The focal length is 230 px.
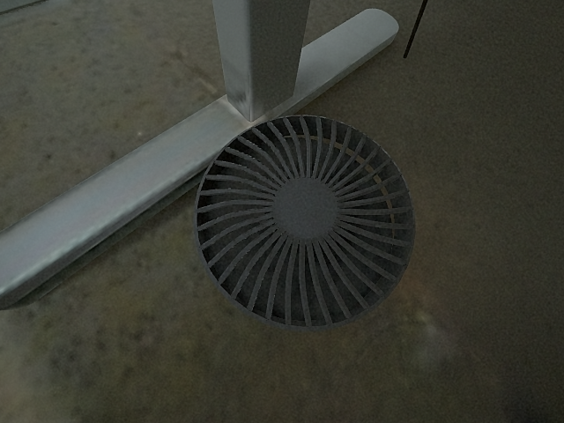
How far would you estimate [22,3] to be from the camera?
36.1 centimetres

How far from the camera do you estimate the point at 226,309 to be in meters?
0.251

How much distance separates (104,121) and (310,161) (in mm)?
291

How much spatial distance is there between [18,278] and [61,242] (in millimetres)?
42

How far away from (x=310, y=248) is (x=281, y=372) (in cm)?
14.1

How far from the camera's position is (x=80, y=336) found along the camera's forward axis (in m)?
0.230

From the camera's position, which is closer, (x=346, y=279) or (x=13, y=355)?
(x=346, y=279)

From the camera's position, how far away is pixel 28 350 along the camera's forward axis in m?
0.223

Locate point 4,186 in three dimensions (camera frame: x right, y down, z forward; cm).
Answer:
(-31.9, -2.9, 27.2)

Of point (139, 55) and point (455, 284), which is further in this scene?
point (139, 55)

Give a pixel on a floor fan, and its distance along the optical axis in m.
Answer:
[278, 198], 0.208 m

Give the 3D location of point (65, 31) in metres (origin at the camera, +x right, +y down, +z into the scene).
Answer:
(-0.330, -0.275, 0.359)

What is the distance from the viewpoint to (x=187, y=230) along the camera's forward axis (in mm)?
275

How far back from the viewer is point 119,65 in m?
0.348

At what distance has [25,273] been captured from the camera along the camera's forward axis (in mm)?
216

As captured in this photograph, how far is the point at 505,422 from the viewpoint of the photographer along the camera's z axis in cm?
24.0

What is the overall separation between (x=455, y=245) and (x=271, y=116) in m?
0.296
